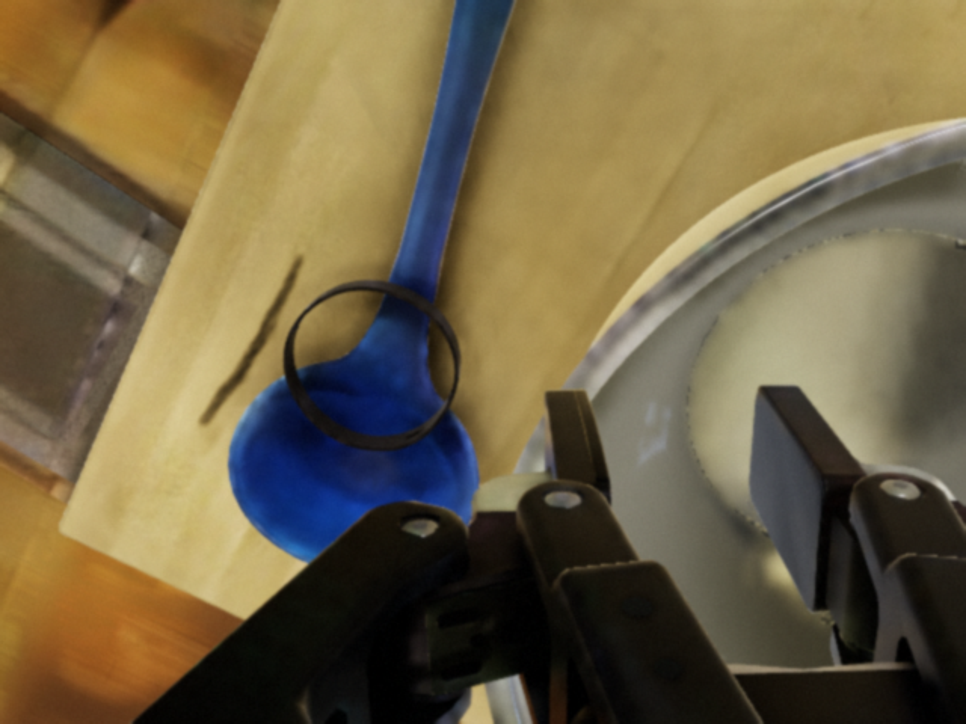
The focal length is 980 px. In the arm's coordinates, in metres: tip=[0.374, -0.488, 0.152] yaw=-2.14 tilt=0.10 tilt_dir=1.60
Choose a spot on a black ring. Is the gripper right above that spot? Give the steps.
Black ring: at (388, 288)
Going straight down, the gripper lands at: (642, 309)
Gap right in the picture: about -0.077 m
Gap up in the picture: about -0.028 m (measured parallel to the ground, though from here the point appears above the landing spot)
Picture right, in the arm's axes = (cos(yaw), sin(yaw)) = (cos(-2.14), sin(-2.14)) = (-0.539, -0.842)
Picture up, in the arm's axes = (-sin(yaw), cos(yaw)) = (0.842, -0.539)
Move = gap right * picture right + gap up * picture up = -0.077 * (-0.539, -0.842) + (-0.028) * (0.842, -0.539) = (0.018, 0.080) m
New position = tip + move = (0.374, -0.488) + (0.018, 0.080) = (0.392, -0.408) m
Length of the move = sqrt(0.018^2 + 0.080^2) = 0.082 m
Lined up (within 0.02 m)? 0.082 >= 0.02, so no
